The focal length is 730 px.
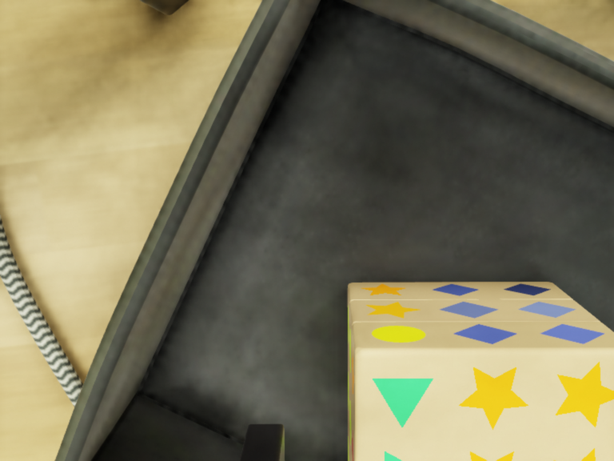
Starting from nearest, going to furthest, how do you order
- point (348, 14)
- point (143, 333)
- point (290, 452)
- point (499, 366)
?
point (499, 366) → point (143, 333) → point (348, 14) → point (290, 452)

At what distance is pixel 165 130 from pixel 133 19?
0.031 m

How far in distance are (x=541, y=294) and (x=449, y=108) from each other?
0.053m

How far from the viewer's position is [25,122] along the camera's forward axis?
20.8 centimetres

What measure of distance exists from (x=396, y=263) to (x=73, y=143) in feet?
0.320

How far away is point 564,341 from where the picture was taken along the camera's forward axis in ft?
0.489

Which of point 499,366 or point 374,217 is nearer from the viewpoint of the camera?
point 499,366

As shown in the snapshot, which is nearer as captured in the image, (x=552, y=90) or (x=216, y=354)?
(x=552, y=90)

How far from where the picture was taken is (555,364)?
0.145 meters

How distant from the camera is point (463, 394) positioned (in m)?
0.147

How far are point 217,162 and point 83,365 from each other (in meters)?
0.100

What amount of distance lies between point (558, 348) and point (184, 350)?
107 mm

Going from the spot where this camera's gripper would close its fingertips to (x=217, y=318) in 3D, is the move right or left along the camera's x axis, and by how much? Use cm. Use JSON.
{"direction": "left", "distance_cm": 6.4}

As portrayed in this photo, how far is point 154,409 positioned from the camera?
213 mm

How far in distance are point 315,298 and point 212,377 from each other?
38mm

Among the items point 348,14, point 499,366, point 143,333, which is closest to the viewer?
point 499,366

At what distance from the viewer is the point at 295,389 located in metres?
0.207

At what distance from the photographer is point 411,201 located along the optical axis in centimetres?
19.5

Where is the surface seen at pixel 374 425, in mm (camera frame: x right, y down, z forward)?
(14, 39, 148)

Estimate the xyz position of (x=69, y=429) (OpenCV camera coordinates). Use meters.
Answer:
(-0.049, 0.041, 0.151)

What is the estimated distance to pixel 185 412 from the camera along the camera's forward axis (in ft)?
0.704

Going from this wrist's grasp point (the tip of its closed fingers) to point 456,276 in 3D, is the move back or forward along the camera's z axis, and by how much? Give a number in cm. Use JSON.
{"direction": "forward", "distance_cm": 3.4}

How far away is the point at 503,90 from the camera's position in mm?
194

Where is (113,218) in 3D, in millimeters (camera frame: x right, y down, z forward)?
(-56, -4, 212)

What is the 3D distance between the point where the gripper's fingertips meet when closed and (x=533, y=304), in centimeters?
3.5

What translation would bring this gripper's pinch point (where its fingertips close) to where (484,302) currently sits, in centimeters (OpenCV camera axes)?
(0.4, -2.9, 1.4)

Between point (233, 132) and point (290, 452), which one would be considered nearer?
point (233, 132)
